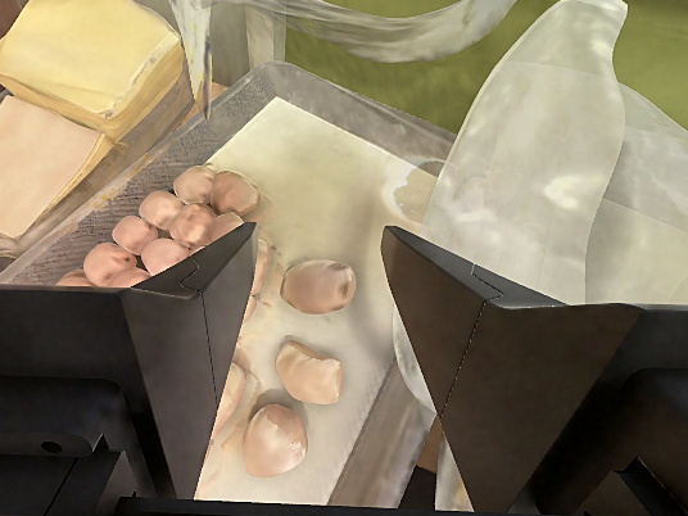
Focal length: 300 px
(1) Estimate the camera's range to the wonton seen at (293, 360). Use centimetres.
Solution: Depth: 19.2cm.
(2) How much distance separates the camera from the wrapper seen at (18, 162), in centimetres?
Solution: It's about 16.9cm away.
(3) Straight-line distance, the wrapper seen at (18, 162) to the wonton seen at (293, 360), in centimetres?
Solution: About 23.9cm apart.
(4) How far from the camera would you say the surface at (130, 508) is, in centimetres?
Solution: Roughly 3.8cm from the viewpoint.
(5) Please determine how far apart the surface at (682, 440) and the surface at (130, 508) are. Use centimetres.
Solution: Roughly 6.4cm in a straight line.
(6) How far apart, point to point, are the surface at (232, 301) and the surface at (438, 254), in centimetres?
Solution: Approximately 5.6cm.
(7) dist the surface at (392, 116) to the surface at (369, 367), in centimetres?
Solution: That's roughly 19.5cm.
